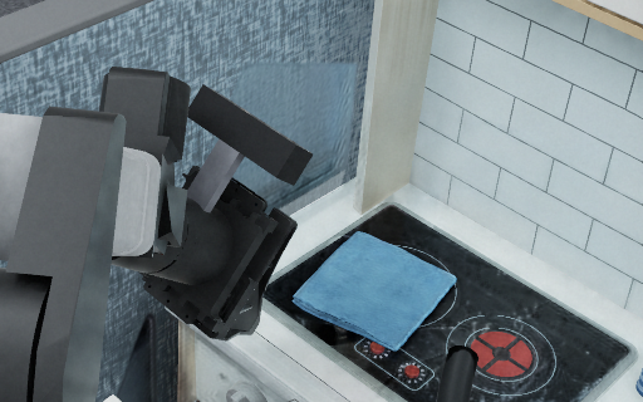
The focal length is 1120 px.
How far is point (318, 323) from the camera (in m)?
0.939
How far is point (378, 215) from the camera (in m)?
1.057
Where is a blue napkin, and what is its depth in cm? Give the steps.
Pixel: (352, 294)
Edges: (322, 264), (426, 316)
Span in pixels = √((426 - 322)² + (316 - 264)²) = 116 px
Physical span ≈ 10.4 cm
Depth = focal length · physical span / span in pixels = 1120 · 10.4 / 116 = 100.4 cm
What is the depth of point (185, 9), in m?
0.931
